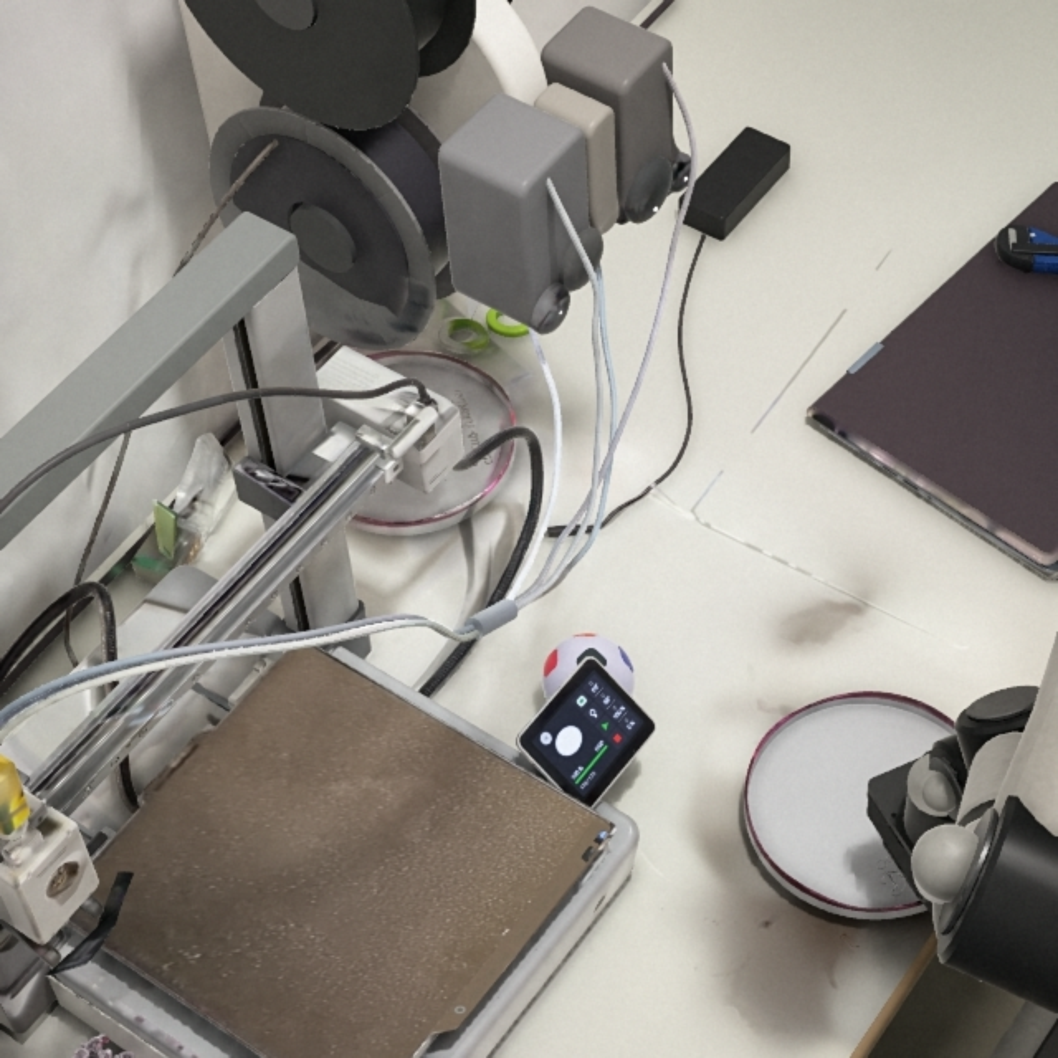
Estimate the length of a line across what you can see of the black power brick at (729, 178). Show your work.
Real span ≈ 5.1 cm
Opposite edges: (712, 162), (757, 203)
Span in the image = √((757 - 712)² + (203 - 162)²) = 61 px
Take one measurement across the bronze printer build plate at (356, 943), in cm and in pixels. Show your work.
Real span ≈ 26.1 cm
Opposite edges: (226, 1031), (441, 719)
Span in the image = √((441 - 226)² + (1031 - 719)²) = 379 px
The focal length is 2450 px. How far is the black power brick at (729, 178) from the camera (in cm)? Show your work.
Distance = focal length · real span / span in the image = 2450 · 5.1 / 61 = 204.8 cm
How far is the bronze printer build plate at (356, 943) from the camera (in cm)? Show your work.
Distance = focal length · real span / span in the image = 2450 · 26.1 / 379 = 168.7 cm
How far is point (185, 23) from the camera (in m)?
1.650
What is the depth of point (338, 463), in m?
1.587
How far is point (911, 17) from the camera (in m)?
2.208
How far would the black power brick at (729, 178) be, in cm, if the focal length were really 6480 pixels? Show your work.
Distance = focal length · real span / span in the image = 6480 · 5.1 / 61 = 541.8 cm
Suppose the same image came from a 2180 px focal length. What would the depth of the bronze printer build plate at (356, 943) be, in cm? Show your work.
Distance = focal length · real span / span in the image = 2180 · 26.1 / 379 = 150.1 cm
